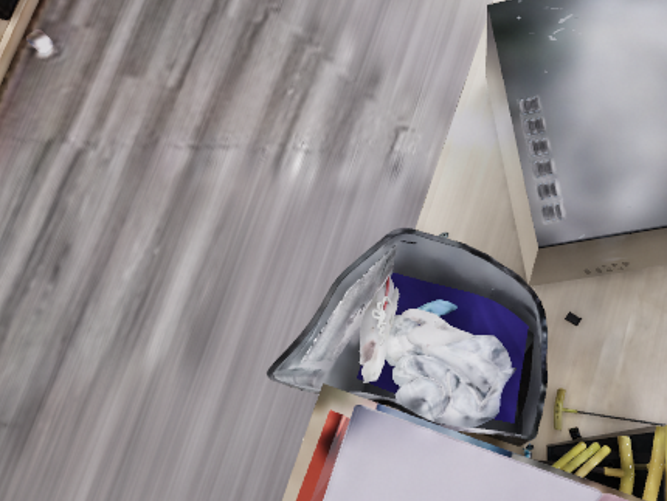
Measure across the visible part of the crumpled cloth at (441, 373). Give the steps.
Real size: about 19.5 cm
Opposite edges: (388, 361), (502, 387)
Size in pixels = sqrt((502 - 388)^2 + (387 - 361)^2) = 117 px
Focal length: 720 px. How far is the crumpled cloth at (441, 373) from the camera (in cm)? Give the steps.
Depth = focal length * real size / size in pixels = 720 * 19.5 / 117 = 120.0 cm
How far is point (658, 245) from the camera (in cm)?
125.2
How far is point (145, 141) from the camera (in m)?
2.750
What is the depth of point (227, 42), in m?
2.786
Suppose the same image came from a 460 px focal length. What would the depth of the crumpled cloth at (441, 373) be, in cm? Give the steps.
Depth = focal length * real size / size in pixels = 460 * 19.5 / 117 = 76.7 cm
